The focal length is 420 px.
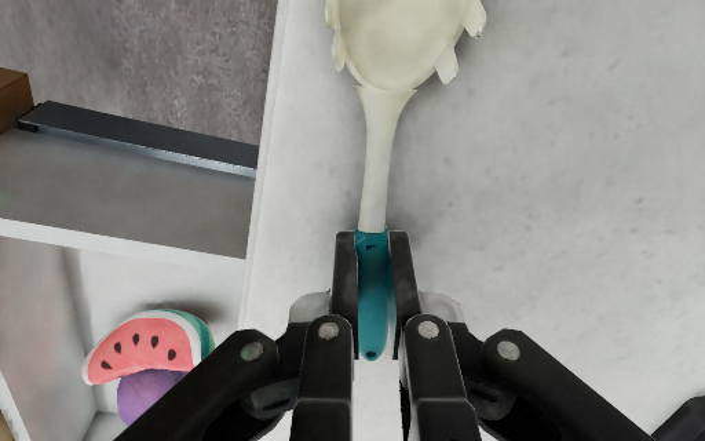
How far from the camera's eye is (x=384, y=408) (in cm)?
22.1

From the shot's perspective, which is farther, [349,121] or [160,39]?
[160,39]

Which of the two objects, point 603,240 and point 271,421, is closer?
point 271,421

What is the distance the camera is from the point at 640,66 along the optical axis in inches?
4.59

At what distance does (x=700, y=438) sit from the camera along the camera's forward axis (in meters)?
0.212

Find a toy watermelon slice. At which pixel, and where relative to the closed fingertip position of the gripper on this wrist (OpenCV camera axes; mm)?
(167,345), offset (-165, 96, 216)

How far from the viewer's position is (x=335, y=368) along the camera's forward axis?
0.096 m

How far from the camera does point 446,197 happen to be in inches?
5.59

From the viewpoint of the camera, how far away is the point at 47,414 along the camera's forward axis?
0.395 m

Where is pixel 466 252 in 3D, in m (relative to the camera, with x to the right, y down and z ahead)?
(0.042, 0.012, 0.157)

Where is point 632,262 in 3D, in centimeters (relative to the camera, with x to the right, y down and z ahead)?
(10.6, 1.6, 16.0)

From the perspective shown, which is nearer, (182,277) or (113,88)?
(182,277)

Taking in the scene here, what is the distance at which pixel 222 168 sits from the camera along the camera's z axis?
309mm

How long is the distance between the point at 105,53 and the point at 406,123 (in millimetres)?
1069

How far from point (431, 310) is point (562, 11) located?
0.278 ft

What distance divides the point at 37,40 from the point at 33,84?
112 millimetres

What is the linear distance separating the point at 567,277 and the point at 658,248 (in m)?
0.033

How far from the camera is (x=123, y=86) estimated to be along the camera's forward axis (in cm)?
100.3
